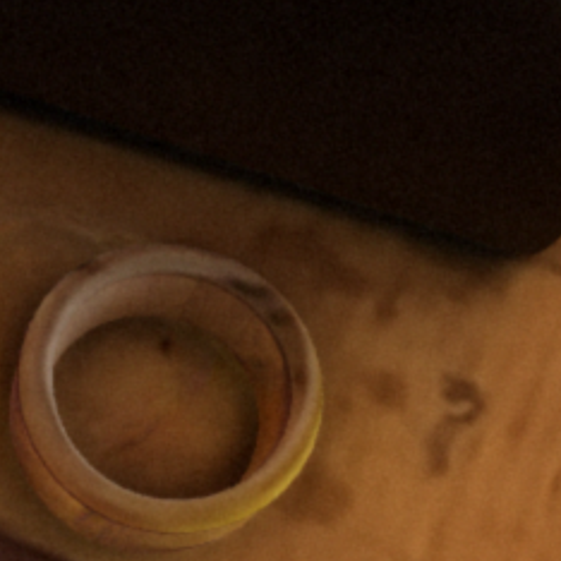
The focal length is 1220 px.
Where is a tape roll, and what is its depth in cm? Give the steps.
Location: (85, 495)
Opposite edges: (41, 498), (280, 293)
Span in the image = √((280 - 41)² + (498 - 293)²) = 315 px
True span ≈ 4.8 cm
Distance from the camera = focal length × true span / span in the image = 1220 × 4.8 / 315 = 18.6 cm
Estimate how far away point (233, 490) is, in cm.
18.0
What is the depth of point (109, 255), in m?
0.185
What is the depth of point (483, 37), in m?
0.165
